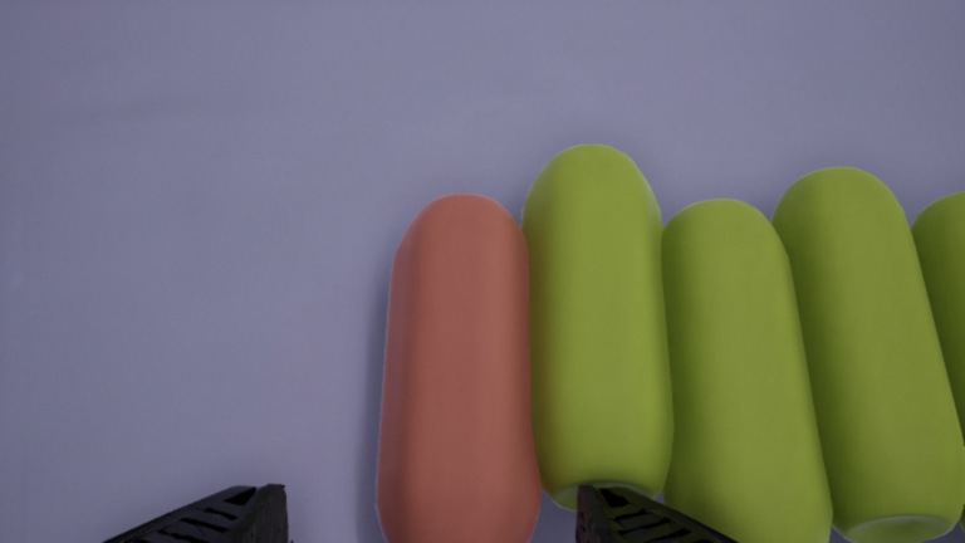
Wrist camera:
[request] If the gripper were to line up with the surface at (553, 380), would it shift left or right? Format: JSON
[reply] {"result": "right"}
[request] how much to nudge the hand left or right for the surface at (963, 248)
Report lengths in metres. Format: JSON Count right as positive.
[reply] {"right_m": 0.071}
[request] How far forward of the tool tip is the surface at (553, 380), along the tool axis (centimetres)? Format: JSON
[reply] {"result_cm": 0.7}
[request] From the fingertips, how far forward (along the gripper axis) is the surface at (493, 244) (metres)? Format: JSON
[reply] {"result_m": 0.022}
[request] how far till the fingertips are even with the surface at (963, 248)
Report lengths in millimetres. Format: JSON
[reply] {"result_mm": 23}
